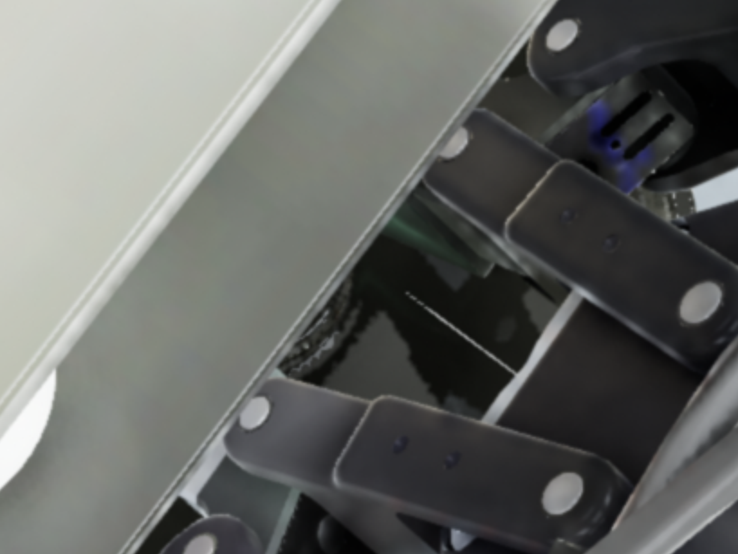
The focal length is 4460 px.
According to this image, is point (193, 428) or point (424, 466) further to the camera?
point (424, 466)

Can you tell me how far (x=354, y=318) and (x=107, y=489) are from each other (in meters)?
0.119

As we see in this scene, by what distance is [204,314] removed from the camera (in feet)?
1.553

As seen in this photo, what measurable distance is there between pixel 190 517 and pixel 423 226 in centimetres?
5.5

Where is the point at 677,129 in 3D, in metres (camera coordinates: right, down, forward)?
(0.038, -0.018, 0.544)

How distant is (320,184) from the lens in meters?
0.476

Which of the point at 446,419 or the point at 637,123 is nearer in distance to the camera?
the point at 446,419

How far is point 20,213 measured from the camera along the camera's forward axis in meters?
0.303

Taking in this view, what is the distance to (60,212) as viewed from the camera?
0.303 meters

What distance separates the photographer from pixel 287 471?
52.4 cm

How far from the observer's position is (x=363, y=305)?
0.586 metres

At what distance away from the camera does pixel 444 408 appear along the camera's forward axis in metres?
0.585

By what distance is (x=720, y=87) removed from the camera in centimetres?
54.5

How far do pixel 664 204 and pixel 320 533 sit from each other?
89 mm

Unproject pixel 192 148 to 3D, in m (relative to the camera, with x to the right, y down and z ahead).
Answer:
(-0.012, -0.009, 0.304)

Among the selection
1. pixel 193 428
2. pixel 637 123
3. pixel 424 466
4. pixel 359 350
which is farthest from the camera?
pixel 359 350

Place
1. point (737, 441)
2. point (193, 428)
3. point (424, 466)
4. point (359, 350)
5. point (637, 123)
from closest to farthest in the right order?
1. point (737, 441)
2. point (193, 428)
3. point (424, 466)
4. point (637, 123)
5. point (359, 350)

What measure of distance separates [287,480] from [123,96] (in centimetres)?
22.5

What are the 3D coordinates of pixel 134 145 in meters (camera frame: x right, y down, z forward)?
(-0.016, -0.009, 0.304)

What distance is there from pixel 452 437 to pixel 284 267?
0.039 metres

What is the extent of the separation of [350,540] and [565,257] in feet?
0.162

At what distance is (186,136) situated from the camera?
0.304 meters

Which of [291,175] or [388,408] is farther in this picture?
[388,408]
